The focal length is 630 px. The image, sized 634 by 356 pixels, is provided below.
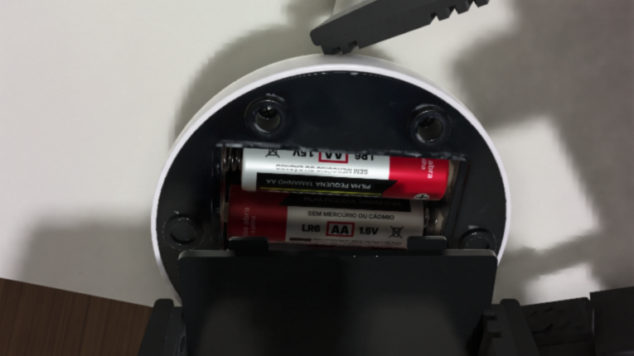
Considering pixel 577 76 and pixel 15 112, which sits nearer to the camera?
pixel 577 76

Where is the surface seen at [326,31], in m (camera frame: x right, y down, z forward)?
(0.002, -0.032, 0.136)

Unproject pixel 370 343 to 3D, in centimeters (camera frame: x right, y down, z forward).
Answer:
(1.1, 3.3, 12.7)

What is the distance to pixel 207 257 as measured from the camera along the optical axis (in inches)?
4.61

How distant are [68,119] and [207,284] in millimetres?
121

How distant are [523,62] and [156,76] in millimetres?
120

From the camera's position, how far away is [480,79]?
19.9 centimetres

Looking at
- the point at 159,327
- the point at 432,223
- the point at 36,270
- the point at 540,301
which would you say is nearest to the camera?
the point at 159,327

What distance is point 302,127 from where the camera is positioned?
138 millimetres

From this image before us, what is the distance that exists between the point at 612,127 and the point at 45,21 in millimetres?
191

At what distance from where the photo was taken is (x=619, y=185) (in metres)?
0.190

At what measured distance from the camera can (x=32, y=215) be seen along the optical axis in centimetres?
21.2

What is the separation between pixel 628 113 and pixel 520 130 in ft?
0.107

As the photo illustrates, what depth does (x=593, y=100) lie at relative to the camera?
194 millimetres

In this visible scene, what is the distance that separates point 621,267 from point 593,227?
1.4 cm

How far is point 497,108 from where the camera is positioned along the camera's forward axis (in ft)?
0.647

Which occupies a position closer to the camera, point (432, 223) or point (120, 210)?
point (432, 223)

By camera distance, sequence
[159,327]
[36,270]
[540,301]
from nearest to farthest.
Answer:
[159,327], [540,301], [36,270]

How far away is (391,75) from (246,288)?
0.054m

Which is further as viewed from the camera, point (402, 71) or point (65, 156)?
point (65, 156)

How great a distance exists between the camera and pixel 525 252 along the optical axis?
0.628 feet

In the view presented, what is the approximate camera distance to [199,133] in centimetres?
13.7

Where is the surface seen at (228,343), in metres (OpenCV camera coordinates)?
(-0.018, 0.033, 0.126)
